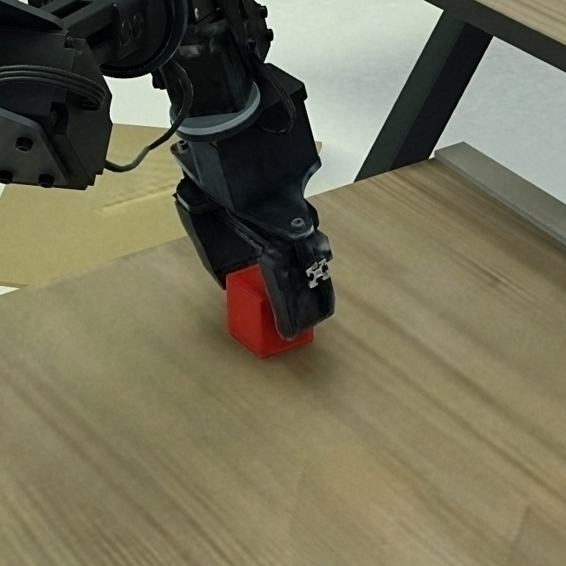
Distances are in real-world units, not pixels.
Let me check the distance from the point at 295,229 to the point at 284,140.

approximately 4.4 centimeters

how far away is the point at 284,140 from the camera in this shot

approximately 85.1 centimeters

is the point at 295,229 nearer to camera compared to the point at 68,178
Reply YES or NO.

NO

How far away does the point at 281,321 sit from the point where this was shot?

approximately 87.5 centimeters

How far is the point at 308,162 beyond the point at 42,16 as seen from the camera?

approximately 33.4 centimeters

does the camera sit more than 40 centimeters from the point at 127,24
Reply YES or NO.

YES

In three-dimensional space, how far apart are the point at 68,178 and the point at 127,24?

approximately 15.3 centimeters

